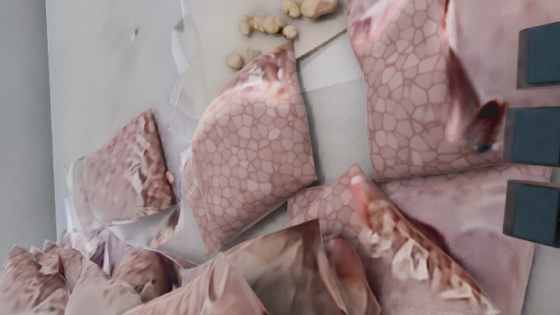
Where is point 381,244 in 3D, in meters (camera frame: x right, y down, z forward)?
(0.073, 0.061, 0.244)

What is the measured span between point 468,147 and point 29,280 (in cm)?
57.4

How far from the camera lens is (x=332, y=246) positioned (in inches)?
9.49

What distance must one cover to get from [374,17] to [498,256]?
0.190 m

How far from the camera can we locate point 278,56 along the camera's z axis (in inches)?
13.51

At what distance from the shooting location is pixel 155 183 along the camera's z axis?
19.43 inches

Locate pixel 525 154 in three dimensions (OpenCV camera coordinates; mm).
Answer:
(104, -1, 141)

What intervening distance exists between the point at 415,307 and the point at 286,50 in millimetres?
246

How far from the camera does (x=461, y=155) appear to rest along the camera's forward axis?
0.747 feet

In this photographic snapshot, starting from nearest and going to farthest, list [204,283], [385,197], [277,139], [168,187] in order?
[204,283], [385,197], [277,139], [168,187]

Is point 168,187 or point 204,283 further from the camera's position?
point 168,187

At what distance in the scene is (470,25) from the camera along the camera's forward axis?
209mm

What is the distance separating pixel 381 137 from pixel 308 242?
9.4cm

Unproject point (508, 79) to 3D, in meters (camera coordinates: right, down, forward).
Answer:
(0.133, -0.045, 0.196)

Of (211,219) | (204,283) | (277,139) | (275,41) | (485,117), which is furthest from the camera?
(211,219)

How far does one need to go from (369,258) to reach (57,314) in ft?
1.477

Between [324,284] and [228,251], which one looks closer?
[324,284]

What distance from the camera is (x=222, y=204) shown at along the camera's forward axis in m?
0.367

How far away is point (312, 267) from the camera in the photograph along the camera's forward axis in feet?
0.743

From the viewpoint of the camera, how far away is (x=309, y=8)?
0.314 metres

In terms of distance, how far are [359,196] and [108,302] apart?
28.1 centimetres

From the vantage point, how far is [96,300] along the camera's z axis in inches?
15.63

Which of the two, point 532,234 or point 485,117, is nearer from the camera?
point 532,234
